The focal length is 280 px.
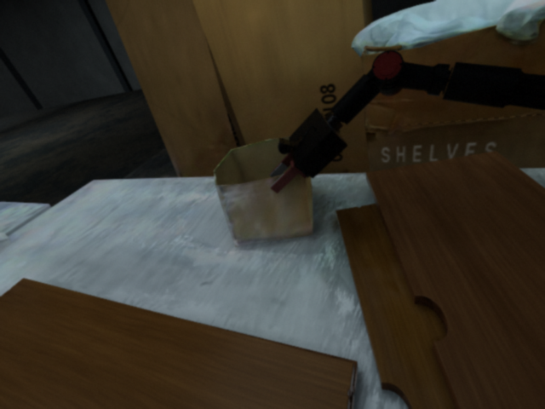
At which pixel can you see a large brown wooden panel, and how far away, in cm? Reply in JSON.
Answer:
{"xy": [381, 287], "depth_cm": 50.2}

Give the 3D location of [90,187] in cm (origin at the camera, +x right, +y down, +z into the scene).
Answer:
(-84.6, -7.7, 130.3)

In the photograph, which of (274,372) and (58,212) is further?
(58,212)

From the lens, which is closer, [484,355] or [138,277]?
[484,355]

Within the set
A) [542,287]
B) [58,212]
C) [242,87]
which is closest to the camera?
[542,287]

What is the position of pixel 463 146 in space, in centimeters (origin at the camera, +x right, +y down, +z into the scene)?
(72.7, -21.9, 106.5)

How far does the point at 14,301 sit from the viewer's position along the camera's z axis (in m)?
0.68

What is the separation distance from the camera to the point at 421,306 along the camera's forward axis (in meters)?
0.46

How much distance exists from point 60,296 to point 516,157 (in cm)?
149.3

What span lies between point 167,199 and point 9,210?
88.4 centimetres

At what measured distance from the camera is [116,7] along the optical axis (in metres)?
1.81

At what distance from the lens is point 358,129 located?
161.1 centimetres

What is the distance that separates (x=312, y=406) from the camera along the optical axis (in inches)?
14.21

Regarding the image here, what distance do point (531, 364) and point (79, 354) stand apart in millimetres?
696

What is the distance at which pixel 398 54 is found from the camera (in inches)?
18.74

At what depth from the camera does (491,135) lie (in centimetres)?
100.2

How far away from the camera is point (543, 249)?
46.0 cm
